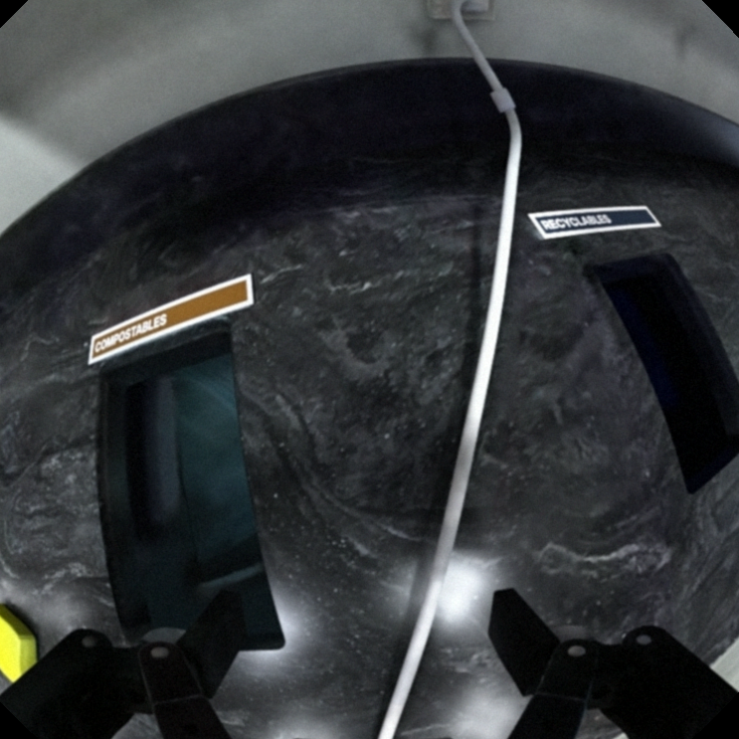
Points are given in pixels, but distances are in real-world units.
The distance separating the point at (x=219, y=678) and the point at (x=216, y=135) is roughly 0.377 metres.
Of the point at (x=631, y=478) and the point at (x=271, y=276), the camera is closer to the point at (x=631, y=478).
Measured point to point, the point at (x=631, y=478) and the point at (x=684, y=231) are 0.319 metres apart.
